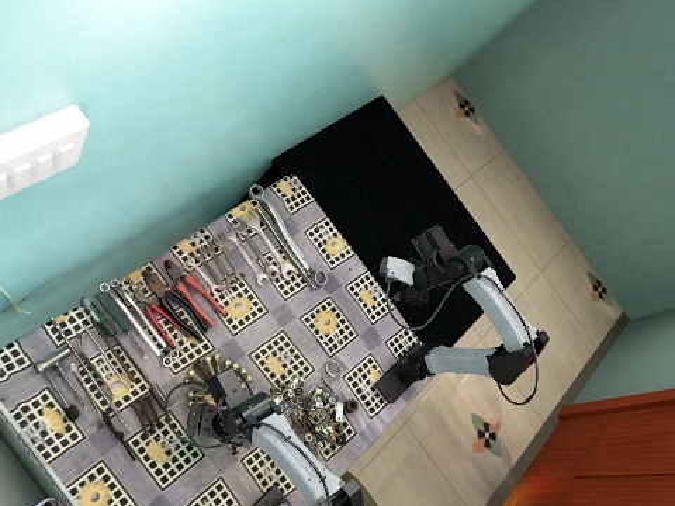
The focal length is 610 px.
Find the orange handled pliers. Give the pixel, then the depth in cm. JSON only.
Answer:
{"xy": [175, 276], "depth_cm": 146.5}

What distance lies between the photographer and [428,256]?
140.6 centimetres

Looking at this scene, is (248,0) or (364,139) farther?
(364,139)

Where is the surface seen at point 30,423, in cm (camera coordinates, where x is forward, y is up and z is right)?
(120.0, -34.8, -62.6)

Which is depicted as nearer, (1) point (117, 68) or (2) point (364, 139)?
(1) point (117, 68)

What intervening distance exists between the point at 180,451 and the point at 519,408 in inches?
74.23

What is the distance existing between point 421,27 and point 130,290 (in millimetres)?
995

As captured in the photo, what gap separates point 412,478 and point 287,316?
115.5cm

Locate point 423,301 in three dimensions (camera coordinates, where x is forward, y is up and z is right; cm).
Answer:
(147.7, -11.6, 20.3)

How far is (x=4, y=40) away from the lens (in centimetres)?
50.0

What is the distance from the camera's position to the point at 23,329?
64.55 inches

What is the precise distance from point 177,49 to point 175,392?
0.871 metres

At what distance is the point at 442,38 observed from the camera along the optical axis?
201.5 centimetres

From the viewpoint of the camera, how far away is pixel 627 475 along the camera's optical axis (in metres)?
2.244

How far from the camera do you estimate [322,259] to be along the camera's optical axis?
1.709 metres

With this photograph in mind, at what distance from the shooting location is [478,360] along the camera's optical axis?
143.0 cm

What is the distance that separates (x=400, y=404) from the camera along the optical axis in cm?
167.5
